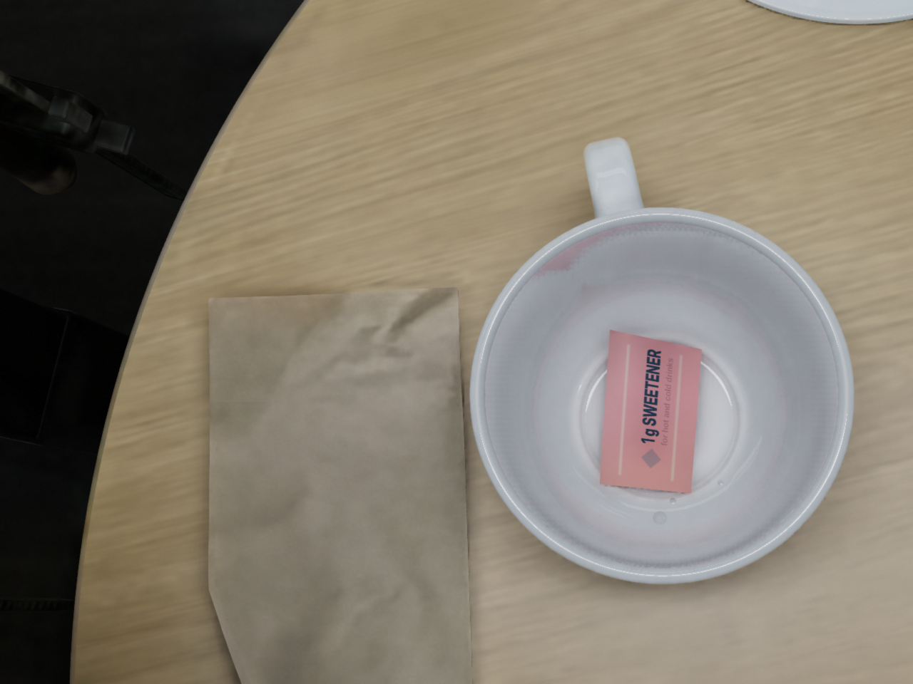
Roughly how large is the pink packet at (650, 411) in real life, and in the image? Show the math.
True size ≈ 5.6 cm
Edges: (645, 488), (655, 339)
Size in the image = √((655 − 645)² + (488 − 339)²) = 149 px
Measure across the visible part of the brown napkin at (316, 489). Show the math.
True size ≈ 10.2 cm
Edges: (209, 493), (465, 485)
Size in the image = √((465 − 209)² + (493 − 485)²) = 256 px
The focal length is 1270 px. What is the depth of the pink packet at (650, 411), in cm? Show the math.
Depth = focal length × true size ÷ size in the image = 1270 × 5.6 ÷ 149 = 47.7 cm
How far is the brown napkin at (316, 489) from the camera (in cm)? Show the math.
Depth = focal length × true size ÷ size in the image = 1270 × 10.2 ÷ 256 = 50.6 cm
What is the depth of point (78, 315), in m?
0.787
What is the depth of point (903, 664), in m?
0.458
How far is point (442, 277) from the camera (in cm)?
51.0
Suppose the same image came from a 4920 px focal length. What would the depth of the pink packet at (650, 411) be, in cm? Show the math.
Depth = focal length × true size ÷ size in the image = 4920 × 5.6 ÷ 149 = 184.9 cm
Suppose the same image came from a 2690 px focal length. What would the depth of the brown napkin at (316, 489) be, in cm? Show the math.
Depth = focal length × true size ÷ size in the image = 2690 × 10.2 ÷ 256 = 107.2 cm
